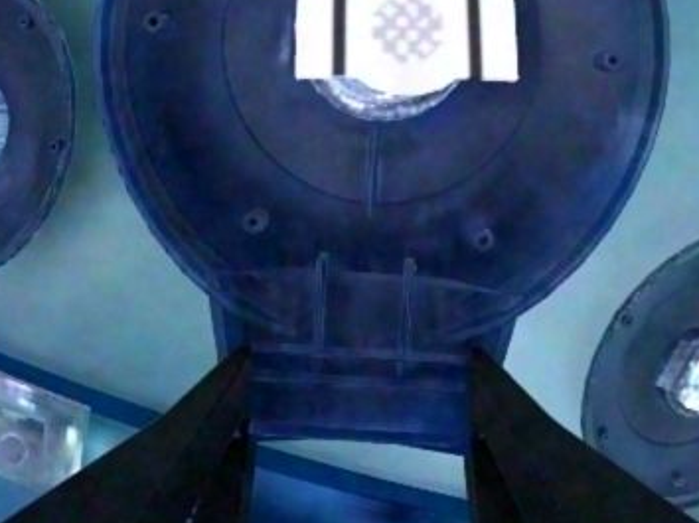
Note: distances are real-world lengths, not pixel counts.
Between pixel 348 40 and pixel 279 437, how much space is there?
0.244 ft

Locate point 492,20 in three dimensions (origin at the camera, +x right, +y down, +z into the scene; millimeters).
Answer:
(26, -44, 101)

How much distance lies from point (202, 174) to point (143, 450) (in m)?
0.059

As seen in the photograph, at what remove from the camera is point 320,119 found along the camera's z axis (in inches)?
4.59

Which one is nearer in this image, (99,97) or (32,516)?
(32,516)

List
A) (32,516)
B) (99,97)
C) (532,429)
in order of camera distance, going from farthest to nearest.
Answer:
(99,97), (532,429), (32,516)

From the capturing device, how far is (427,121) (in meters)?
0.116

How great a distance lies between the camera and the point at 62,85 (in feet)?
0.563

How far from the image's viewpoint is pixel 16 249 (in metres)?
0.172

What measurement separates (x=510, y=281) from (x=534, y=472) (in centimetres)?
4.7

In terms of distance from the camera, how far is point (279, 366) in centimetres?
11.1

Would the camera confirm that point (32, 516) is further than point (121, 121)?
No

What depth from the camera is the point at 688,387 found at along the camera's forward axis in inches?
7.27

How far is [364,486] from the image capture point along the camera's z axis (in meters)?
0.202

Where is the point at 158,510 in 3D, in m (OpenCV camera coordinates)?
(-0.022, 0.029, 0.063)

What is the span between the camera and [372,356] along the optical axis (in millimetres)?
110

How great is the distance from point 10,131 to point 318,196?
0.132 m

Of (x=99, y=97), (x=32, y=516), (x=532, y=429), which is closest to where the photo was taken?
(x=32, y=516)

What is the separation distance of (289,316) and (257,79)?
0.155ft

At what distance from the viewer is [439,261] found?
117 mm

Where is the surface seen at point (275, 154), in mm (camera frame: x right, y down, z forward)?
(-15, -21, 118)

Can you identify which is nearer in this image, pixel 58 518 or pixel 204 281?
pixel 58 518
